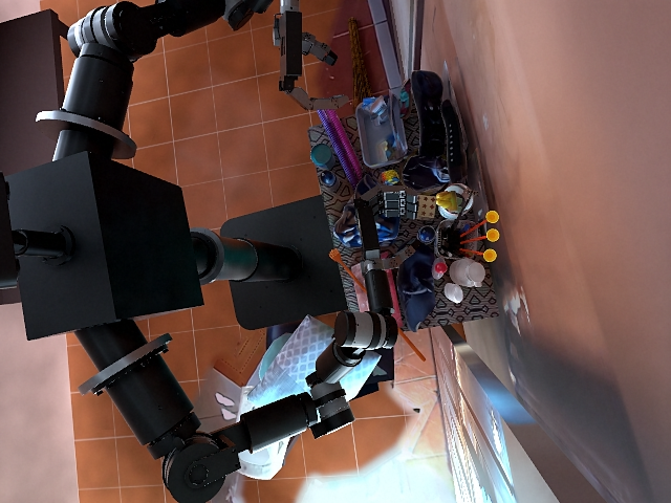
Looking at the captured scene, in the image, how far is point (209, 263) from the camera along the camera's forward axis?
103.6 centimetres

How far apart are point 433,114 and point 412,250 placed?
335mm

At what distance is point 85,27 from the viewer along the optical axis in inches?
29.14

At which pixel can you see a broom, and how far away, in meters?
(352,25), 2.232 meters

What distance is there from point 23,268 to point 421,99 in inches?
34.83

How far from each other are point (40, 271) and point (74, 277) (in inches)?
2.65

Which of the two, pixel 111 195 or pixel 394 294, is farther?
pixel 394 294

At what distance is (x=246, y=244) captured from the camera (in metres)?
1.30

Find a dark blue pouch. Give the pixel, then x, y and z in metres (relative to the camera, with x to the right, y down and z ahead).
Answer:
(418, 264), at (0.211, 0.033, 0.968)

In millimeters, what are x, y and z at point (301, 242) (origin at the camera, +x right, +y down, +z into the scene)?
(-165, -43, 1854)

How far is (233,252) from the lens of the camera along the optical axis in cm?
114.8

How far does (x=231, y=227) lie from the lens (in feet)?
6.30

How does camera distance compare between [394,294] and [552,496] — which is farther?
[394,294]

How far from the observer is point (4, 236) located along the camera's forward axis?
1.576 feet

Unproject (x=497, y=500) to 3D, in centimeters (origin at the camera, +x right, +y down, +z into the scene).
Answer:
(27.9, 43.0, 66.1)

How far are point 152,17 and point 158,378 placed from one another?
71.2cm

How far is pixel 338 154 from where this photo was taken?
1.07m

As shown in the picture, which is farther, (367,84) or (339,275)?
(367,84)

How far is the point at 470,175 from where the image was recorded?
38.43 inches
